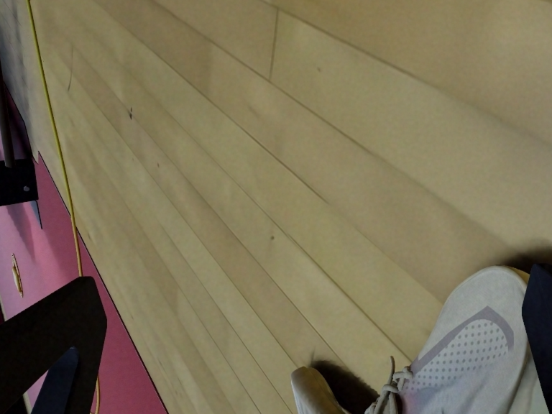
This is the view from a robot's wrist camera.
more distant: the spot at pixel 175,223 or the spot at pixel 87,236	The spot at pixel 87,236.
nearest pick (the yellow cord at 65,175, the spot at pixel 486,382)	The spot at pixel 486,382.
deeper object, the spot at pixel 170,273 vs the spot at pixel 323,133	The spot at pixel 170,273.
